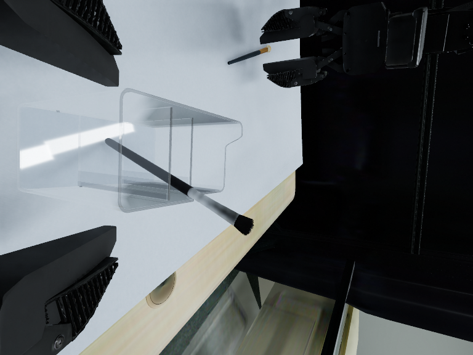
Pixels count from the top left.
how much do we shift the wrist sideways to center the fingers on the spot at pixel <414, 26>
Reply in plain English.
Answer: The left/right displacement of the spot at pixel <414, 26> relative to the tool tip is 21.9 cm right.
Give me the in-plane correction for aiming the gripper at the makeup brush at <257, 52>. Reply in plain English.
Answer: In the wrist camera view, aligning the jaws with the makeup brush at <257, 52> takes a move of 7.2 cm right and 18.2 cm up.
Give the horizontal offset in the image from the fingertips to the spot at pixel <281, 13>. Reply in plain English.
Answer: Seen from the wrist camera, the spot at pixel <281, 13> is offset from the fingertips by 10.8 cm right.
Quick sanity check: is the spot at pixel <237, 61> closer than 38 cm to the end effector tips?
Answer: Yep
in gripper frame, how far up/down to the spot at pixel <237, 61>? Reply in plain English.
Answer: The up/down offset of the spot at pixel <237, 61> from the tool axis, in the gripper frame, is 14.8 cm up.
